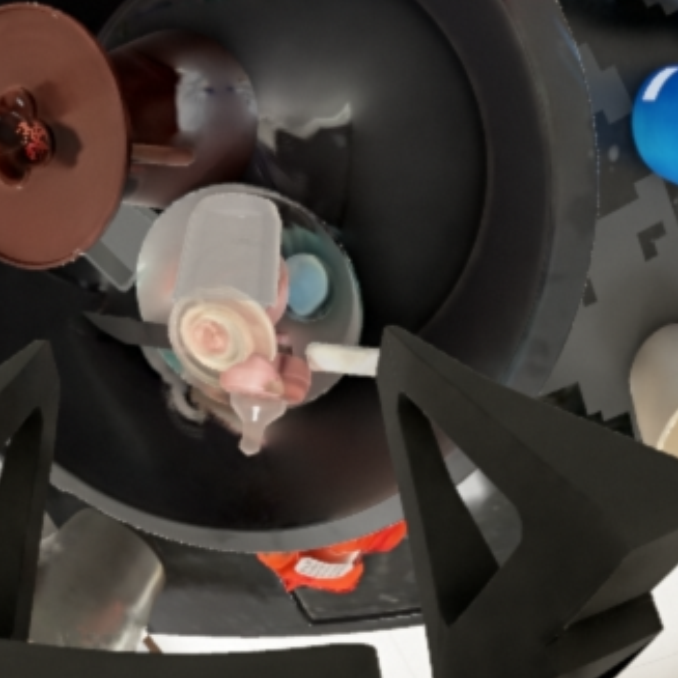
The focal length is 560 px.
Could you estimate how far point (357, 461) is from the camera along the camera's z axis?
0.299 metres

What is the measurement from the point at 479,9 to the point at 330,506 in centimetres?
23.8

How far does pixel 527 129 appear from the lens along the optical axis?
0.207 meters

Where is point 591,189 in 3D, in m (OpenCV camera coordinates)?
(0.094, -0.048, 0.185)

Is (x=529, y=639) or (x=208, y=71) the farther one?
(x=208, y=71)

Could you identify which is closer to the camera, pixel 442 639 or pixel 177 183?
pixel 442 639

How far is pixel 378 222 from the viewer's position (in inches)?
13.80

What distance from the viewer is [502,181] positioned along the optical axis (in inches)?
10.80

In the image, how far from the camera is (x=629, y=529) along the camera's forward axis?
53mm

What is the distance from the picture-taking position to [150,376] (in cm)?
38.9

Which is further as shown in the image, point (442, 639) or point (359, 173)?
point (359, 173)

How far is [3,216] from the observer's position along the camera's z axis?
0.770ft

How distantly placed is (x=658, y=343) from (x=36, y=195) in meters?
0.372

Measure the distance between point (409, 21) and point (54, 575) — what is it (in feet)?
1.669

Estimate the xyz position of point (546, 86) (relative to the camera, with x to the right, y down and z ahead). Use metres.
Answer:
(0.077, -0.082, 0.173)

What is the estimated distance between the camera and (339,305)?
36.8cm

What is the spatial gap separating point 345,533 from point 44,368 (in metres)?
0.203
